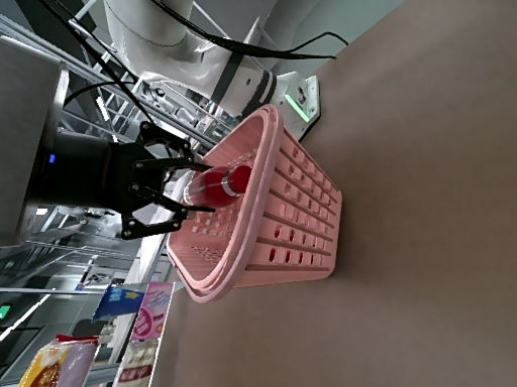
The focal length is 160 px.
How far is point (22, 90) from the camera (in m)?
0.09
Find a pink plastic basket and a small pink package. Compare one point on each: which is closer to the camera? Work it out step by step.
Pink plastic basket: at (310, 197), depth: about 18.3 cm
Small pink package: at (153, 308), depth: about 48.6 cm
Depths: 18.3 < 48.6
Closer to the camera: pink plastic basket
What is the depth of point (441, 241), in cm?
15.3
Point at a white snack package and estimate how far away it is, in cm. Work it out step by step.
Pixel: (129, 376)
Opposite edges: (122, 359), (153, 367)
Apparent size = sqrt((153 - 122)^2 + (367 - 359)^2) = 32 px
Physical size: about 8.1 cm
Depth = focal length * physical size / apparent size = 160 * 8.1 / 32 = 40.5 cm
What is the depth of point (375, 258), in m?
0.19
